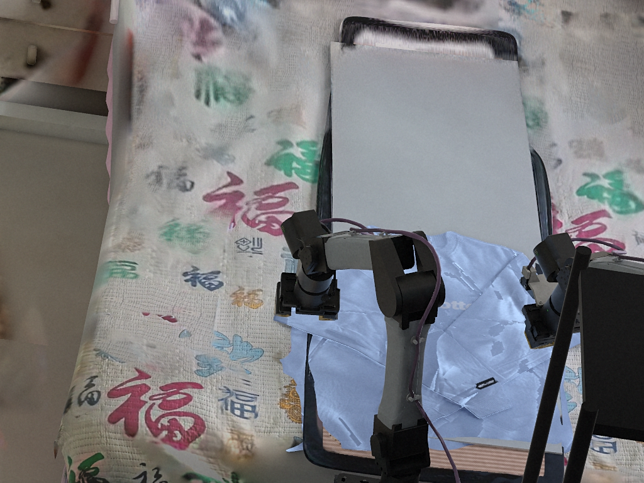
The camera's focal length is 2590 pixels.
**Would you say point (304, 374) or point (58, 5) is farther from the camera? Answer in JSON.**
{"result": "point (58, 5)"}

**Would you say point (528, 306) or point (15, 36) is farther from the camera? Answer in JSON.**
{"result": "point (15, 36)"}

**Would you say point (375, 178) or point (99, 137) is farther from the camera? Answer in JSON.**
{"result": "point (99, 137)"}

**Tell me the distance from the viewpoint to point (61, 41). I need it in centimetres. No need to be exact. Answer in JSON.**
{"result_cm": 579}

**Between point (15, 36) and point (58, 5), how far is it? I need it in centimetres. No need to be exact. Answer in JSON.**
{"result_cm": 13}

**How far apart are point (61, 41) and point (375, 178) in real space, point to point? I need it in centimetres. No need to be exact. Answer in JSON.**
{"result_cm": 105}

